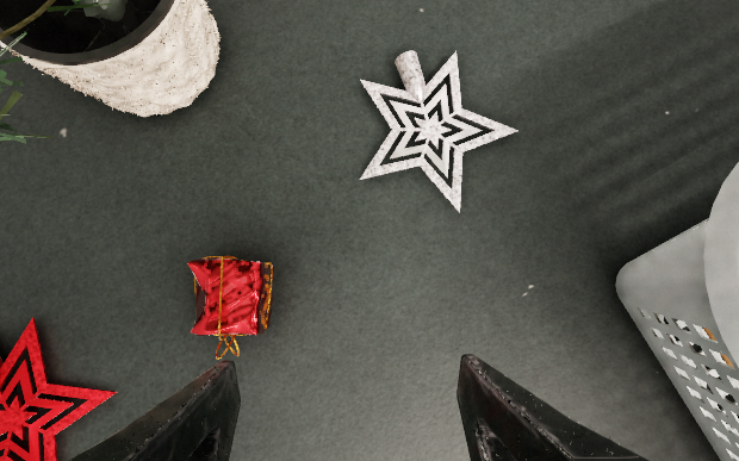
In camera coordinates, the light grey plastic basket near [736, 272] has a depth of 3.9 inches.
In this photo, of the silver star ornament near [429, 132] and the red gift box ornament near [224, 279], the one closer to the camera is the red gift box ornament.
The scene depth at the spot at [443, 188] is 8.1 inches.
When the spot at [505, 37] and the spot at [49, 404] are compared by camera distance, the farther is the spot at [505, 37].
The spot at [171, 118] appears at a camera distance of 8.4 inches.
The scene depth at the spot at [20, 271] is 7.7 inches.
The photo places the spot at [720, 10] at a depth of 9.1 inches.
